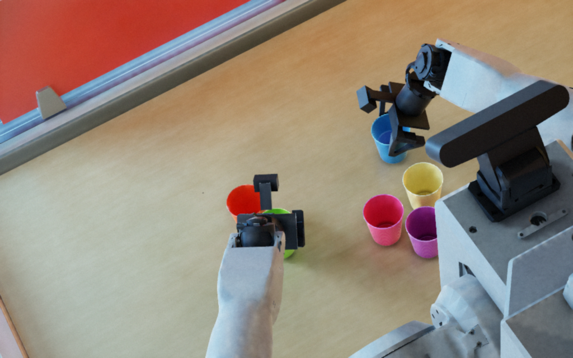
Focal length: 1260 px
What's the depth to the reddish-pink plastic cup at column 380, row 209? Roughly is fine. approx. 2.4 meters
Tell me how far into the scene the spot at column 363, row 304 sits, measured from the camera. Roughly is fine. approx. 2.3 meters
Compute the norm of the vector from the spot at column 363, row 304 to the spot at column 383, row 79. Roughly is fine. approx. 0.5 meters
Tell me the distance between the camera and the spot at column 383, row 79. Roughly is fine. approx. 2.6 meters
